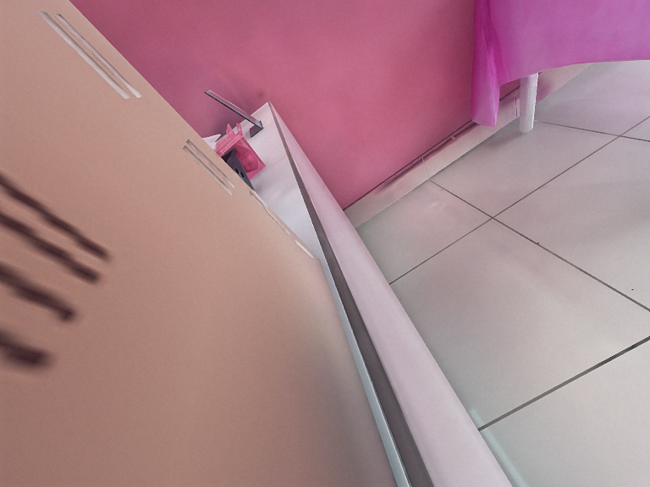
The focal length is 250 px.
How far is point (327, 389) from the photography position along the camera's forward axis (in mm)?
94

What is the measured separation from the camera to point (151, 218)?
0.220 ft

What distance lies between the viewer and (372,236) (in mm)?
1321

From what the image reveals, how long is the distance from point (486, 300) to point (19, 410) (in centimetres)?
101.1

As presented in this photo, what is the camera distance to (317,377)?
0.304 ft

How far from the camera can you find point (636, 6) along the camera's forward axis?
2.028 ft

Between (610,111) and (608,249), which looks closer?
(608,249)

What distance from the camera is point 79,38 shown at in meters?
0.088

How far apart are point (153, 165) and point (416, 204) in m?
1.341

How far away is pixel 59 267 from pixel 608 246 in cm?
115.1

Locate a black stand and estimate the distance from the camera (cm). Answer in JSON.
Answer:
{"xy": [256, 128], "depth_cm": 69.1}

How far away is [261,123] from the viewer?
0.714 meters

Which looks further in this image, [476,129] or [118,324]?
[476,129]

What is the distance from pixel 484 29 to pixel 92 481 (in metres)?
1.412

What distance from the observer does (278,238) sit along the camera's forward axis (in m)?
0.146

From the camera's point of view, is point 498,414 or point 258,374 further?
point 498,414

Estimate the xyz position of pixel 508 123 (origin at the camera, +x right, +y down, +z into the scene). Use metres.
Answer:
(0.960, -0.628, 1.320)

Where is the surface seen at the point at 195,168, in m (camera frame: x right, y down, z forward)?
(-0.055, -0.032, 0.107)
